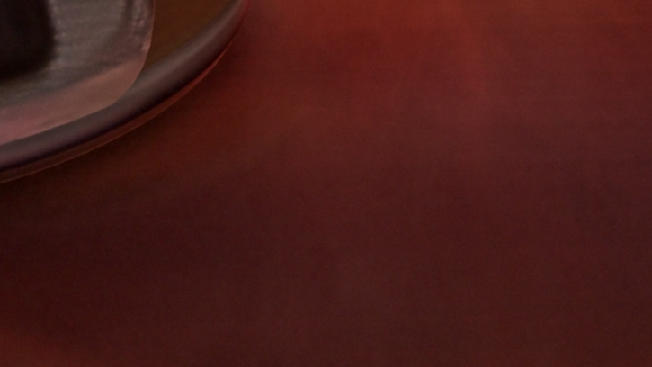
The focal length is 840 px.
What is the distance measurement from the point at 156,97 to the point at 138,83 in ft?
0.037

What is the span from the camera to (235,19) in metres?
0.325

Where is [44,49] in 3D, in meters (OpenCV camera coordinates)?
(-0.078, -0.037, 0.231)

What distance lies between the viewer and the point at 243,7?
334mm

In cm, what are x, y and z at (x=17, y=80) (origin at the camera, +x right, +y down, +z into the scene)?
(-8.6, -2.9, 23.2)

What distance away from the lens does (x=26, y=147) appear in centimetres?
25.9

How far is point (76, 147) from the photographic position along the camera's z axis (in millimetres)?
272

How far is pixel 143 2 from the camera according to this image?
0.247 metres

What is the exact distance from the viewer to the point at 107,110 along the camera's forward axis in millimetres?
273

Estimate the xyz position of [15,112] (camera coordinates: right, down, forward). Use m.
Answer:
(-0.091, -0.021, 0.242)

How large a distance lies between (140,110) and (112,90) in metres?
0.020

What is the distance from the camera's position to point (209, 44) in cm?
30.6

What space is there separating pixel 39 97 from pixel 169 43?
0.058 metres

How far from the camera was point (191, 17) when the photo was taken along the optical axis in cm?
29.2

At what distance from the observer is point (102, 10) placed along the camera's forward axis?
237 millimetres

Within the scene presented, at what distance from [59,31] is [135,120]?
0.059 meters
